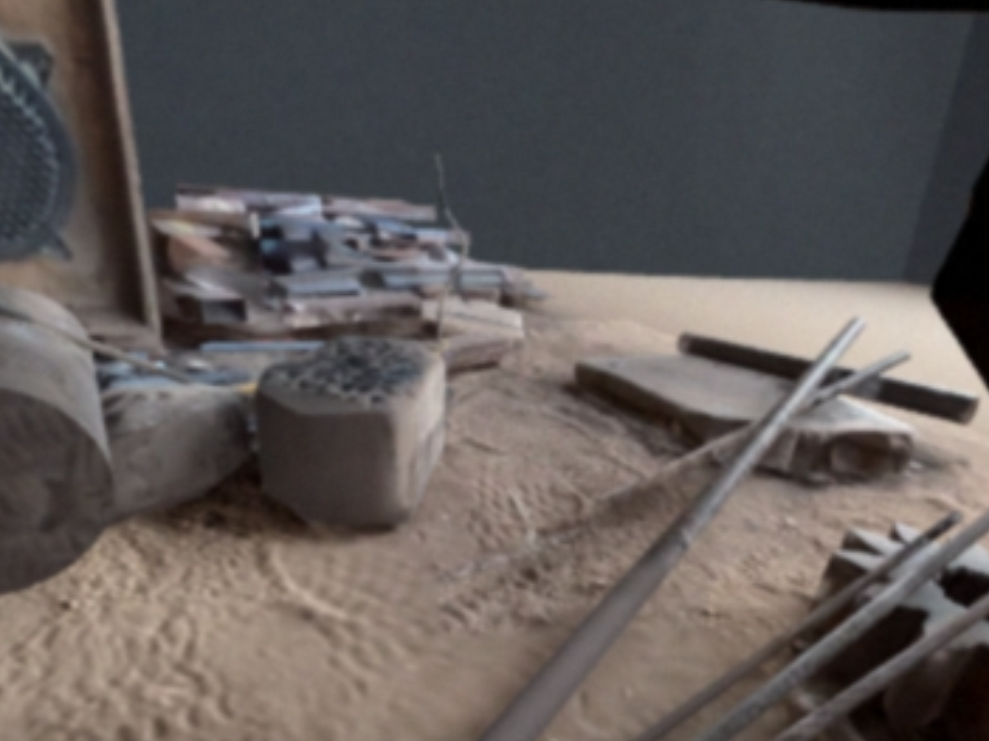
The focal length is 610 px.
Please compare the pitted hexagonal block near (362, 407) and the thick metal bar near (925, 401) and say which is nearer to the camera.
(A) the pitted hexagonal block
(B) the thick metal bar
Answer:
A
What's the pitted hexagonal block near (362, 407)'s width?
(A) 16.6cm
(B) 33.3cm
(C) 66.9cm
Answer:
A
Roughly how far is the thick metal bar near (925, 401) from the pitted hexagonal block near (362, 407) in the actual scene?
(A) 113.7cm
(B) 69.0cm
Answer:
B
